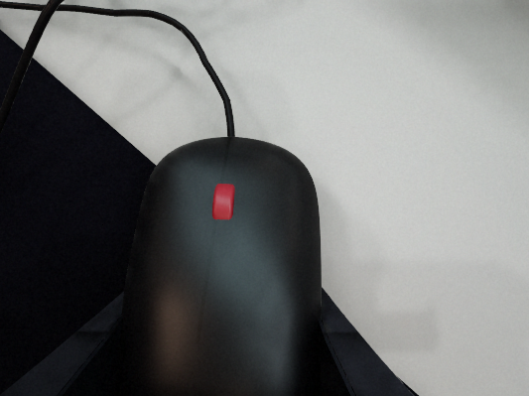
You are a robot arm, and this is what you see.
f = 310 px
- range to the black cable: 9.7 centimeters
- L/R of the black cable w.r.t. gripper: left
